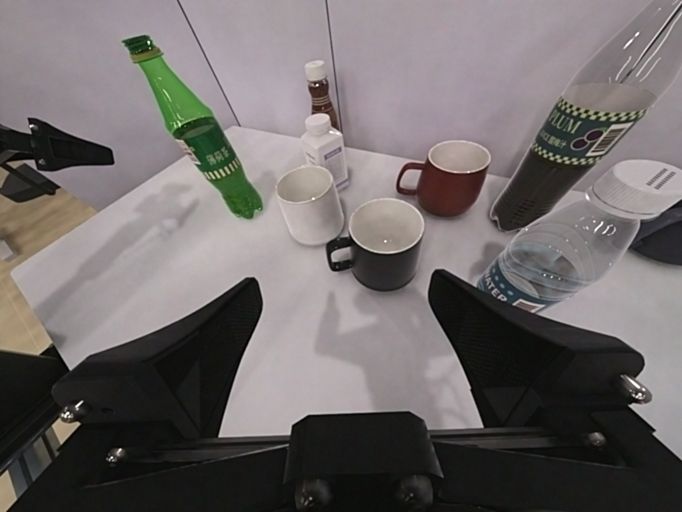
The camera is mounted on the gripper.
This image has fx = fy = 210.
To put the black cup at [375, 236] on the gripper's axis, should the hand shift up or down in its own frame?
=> down
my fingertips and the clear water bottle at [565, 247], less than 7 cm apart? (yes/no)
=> No
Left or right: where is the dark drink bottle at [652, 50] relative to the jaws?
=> right
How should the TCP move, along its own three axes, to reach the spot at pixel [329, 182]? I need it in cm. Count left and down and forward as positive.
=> 1.7, -2.6, 23.5
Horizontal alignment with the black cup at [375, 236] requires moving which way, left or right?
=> right
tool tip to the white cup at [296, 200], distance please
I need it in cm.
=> 26.7
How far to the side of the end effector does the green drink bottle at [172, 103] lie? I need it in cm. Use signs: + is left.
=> 19.5
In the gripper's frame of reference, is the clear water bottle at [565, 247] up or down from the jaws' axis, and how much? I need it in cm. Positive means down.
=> -1.3
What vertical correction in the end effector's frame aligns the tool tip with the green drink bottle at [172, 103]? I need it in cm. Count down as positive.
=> -11.8
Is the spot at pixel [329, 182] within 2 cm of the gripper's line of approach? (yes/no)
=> No
